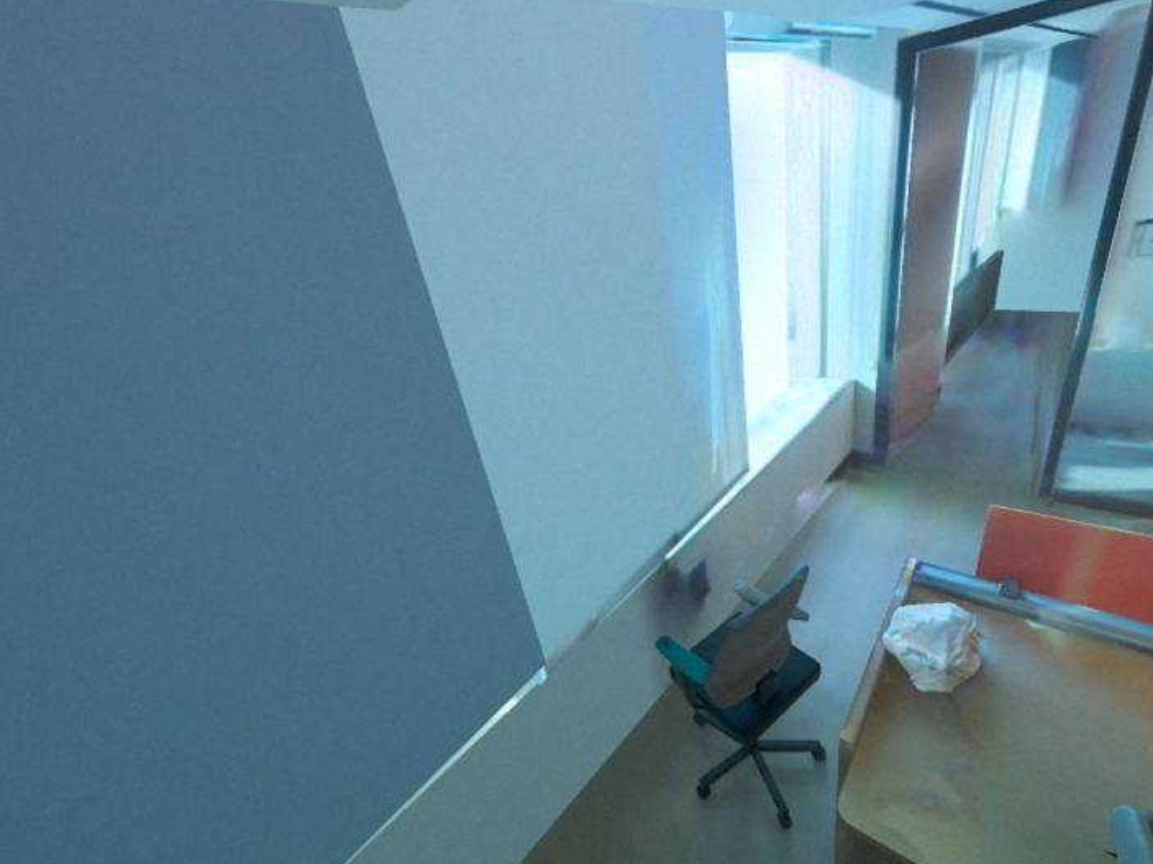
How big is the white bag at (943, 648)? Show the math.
Physical size: about 30.0 cm
Edge pixels: (887, 648), (979, 648)
Apparent size = 979 - 887 = 92 px
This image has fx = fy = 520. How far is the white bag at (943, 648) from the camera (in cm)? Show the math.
Distance = focal length * physical size / apparent size = 520 * 30.0 / 92 = 169.6 cm
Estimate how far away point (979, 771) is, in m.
1.347
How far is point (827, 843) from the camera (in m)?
1.883
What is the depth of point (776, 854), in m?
1.878
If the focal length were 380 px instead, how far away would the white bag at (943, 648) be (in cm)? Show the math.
Distance = focal length * physical size / apparent size = 380 * 30.0 / 92 = 123.9 cm
